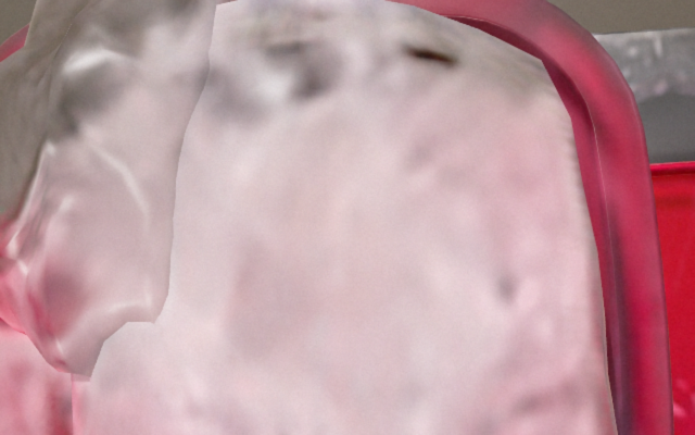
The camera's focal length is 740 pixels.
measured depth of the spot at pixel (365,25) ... 140 mm.
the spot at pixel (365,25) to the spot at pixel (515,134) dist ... 35 mm.
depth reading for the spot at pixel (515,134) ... 136 mm.
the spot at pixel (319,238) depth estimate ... 134 mm.
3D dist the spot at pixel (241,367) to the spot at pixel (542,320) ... 54 mm.
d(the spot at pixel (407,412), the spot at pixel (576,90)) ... 84 mm.
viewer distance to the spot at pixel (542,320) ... 127 mm.
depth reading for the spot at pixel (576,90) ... 167 mm.
